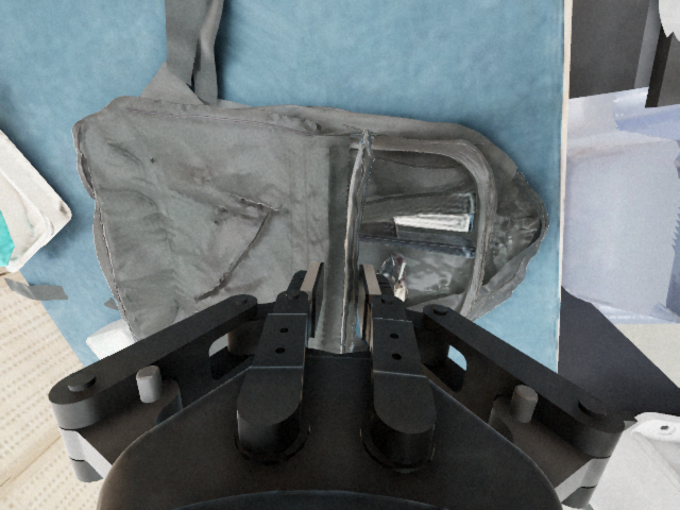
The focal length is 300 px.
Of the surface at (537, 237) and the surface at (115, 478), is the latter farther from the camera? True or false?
False.
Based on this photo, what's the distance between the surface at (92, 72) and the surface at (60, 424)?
39.3 cm.
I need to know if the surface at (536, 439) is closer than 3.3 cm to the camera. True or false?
False.
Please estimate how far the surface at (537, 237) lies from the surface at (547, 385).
25.4 cm.
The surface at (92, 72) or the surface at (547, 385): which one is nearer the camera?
The surface at (547, 385).
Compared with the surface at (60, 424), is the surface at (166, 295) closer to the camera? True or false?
False.
